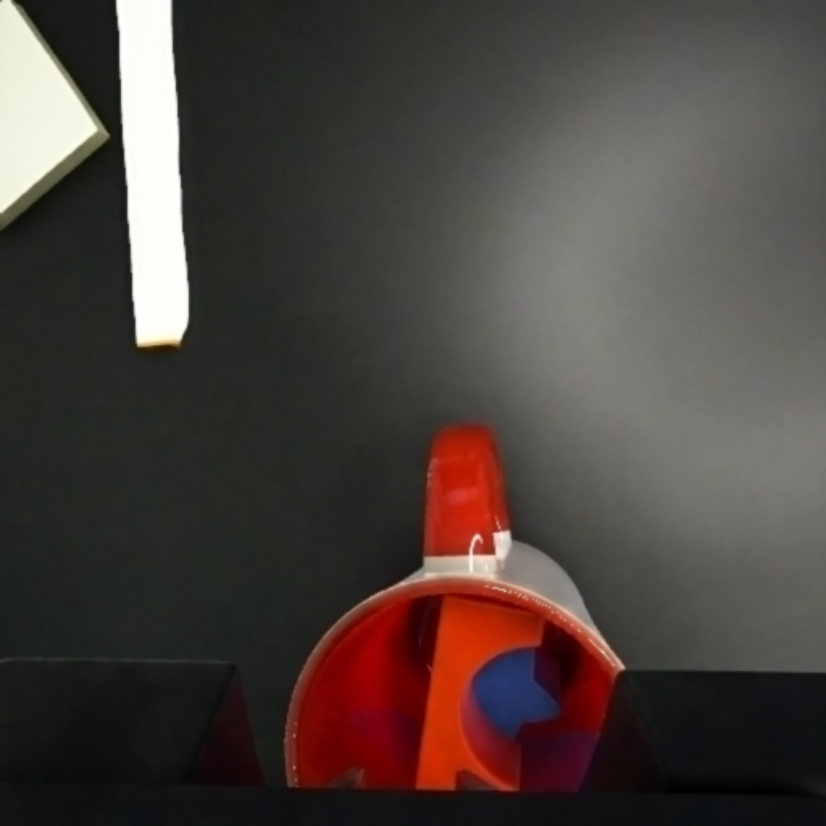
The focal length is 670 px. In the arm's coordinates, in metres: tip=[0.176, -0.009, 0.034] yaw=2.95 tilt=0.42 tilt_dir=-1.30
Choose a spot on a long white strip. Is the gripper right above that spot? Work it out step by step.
Long white strip: at (150, 92)
Spot straight below the gripper: (441, 699)
Offset right in the image: about -0.143 m
Offset up in the image: about 0.219 m
Image right, in the arm's axes = (cos(yaw), sin(yaw)) = (cos(2.95), sin(2.95)) = (-0.982, 0.190)
Image up, in the arm's axes = (-sin(yaw), cos(yaw)) = (-0.190, -0.982)
Move = offset right * image right + offset up * image up = -0.143 * (-0.982, 0.190) + 0.219 * (-0.190, -0.982) = (0.099, -0.242) m
New position = tip + move = (0.176, -0.009) + (0.099, -0.242) = (0.275, -0.251) m
Distance to move = sqrt(0.099^2 + (-0.242)^2) = 0.261 m
Lined up (within 0.02 m)? 0.261 >= 0.02, so no
